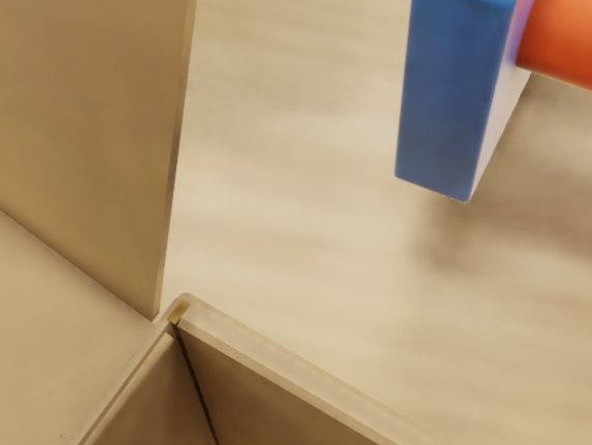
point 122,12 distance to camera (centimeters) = 10
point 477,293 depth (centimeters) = 22
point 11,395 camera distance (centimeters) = 13
